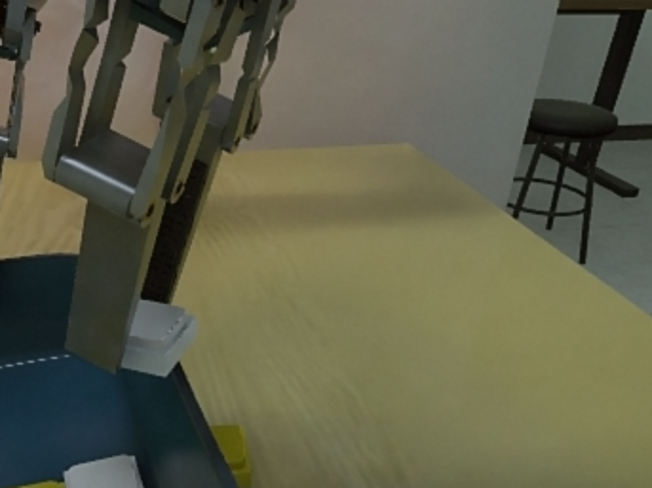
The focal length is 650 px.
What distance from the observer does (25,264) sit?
33.8 centimetres

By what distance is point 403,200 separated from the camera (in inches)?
24.71

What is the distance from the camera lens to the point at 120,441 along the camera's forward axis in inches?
11.60

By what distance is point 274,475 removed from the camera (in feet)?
0.948

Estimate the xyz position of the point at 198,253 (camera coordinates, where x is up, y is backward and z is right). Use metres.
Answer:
(-0.013, -0.494, -0.102)

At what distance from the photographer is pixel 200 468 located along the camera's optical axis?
224 millimetres

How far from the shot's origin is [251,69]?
215 mm

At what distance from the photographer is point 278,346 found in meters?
0.388

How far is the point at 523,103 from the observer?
2.769ft

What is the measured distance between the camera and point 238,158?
0.704m
